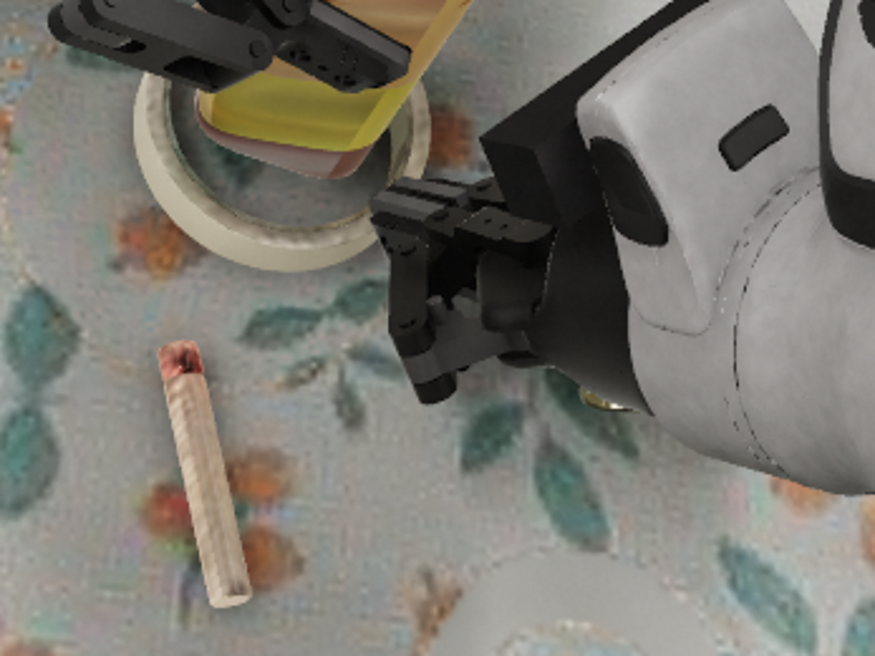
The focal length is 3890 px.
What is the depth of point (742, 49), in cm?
102.4
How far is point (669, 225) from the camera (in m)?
1.01
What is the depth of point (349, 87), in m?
1.12
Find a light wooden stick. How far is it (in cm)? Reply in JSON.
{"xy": [223, 594], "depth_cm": 116.8}
